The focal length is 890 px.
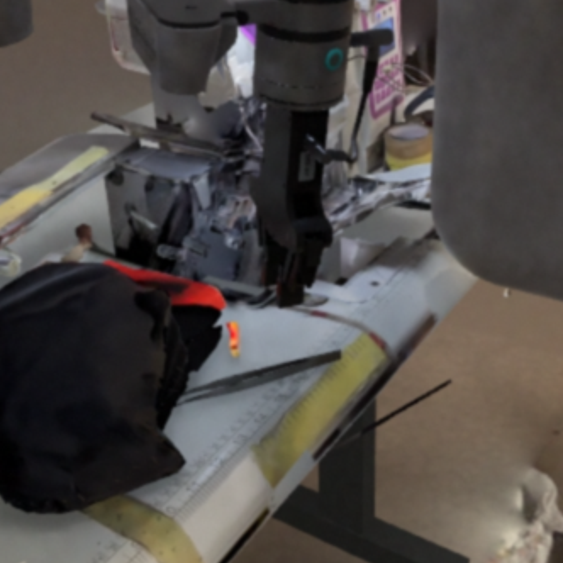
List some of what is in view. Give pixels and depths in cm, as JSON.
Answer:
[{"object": "grey tweezers", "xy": [248, 380], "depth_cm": 64.0}]

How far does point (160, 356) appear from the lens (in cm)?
54.9

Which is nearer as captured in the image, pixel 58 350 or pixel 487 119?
pixel 487 119

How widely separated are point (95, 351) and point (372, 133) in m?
0.45

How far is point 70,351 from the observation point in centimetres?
52.1

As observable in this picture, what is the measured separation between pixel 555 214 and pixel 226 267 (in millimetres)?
436

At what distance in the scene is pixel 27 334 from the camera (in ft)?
1.76

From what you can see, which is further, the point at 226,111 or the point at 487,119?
the point at 226,111

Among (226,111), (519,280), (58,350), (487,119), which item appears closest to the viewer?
(487,119)

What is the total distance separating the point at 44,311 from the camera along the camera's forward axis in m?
0.54

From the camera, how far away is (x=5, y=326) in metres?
0.54

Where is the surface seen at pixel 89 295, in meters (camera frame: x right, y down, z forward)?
(-0.121, 0.009, 0.554)

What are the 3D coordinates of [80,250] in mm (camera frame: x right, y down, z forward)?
(-166, -26, 726)

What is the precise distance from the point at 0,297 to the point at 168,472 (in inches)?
6.83

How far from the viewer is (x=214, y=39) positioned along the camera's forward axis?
0.44m

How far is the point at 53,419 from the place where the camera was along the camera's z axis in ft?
1.71

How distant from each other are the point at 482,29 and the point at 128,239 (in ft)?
1.73

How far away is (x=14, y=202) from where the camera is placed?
2.259 feet
